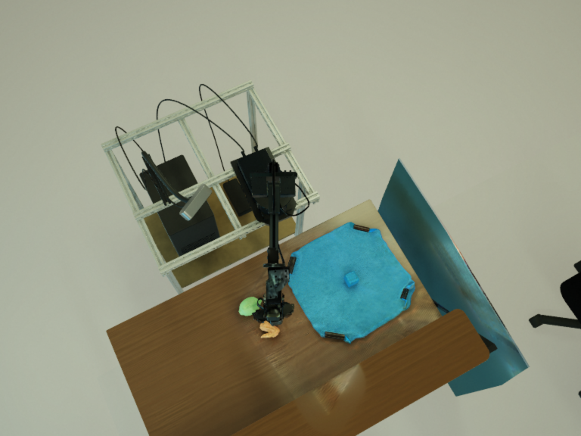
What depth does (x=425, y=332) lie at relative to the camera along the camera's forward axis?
138.5 centimetres

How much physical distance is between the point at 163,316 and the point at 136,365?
0.456ft

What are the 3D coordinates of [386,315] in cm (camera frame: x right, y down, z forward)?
(25.1, 25.3, 152.3)

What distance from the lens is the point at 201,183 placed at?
1.703 metres

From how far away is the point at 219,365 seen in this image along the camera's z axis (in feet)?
4.825

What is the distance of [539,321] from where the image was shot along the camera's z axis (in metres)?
2.206

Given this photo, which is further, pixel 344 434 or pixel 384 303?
pixel 384 303

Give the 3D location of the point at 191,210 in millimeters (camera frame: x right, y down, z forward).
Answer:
(-220, -18, 1304)

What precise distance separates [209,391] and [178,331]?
0.173 meters

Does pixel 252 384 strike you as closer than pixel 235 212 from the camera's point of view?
Yes

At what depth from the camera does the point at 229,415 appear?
1428mm

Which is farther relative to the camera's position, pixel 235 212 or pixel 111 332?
pixel 235 212

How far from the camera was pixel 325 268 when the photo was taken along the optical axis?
1.566 metres

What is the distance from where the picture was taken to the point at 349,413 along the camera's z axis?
51.76 inches

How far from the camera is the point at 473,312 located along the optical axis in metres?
1.613

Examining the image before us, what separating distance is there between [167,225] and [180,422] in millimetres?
664

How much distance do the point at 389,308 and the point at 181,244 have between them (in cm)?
77.4
